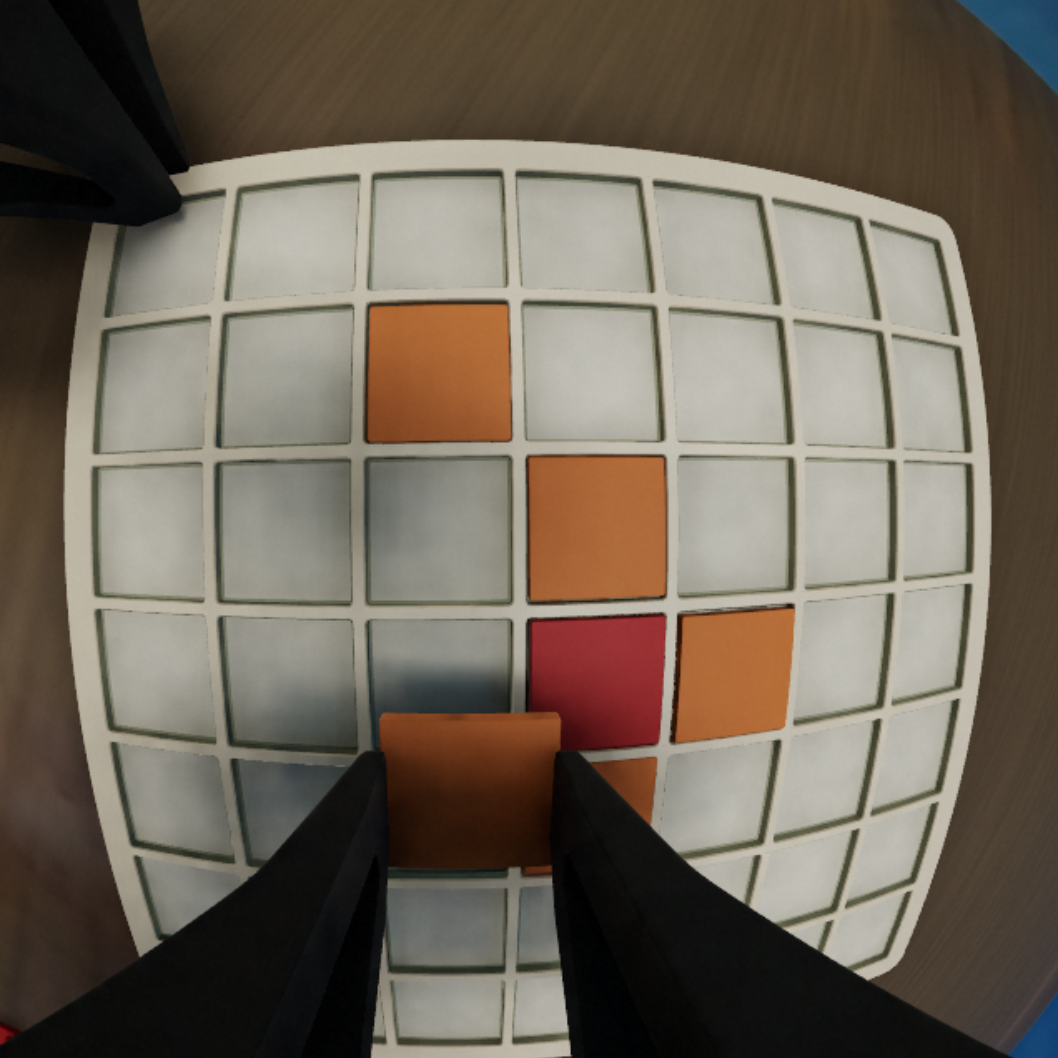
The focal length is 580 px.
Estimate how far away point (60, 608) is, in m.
0.11
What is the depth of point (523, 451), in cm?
10.4
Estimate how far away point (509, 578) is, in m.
0.11
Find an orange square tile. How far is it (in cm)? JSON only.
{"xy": [449, 810], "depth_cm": 7.8}
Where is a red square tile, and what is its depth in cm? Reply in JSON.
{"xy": [622, 706], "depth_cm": 10.3}
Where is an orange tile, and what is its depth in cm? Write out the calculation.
Position in the image: (573, 501)
Endpoints: (595, 457), (597, 598)
Span in pixels = √((597 − 595)² + (598 − 457)²) = 141 px
Actual span ≈ 2.6 cm
Distance from the camera = focal length × actual span ÷ span in pixels = 580 × 2.6 ÷ 141 = 10.7 cm
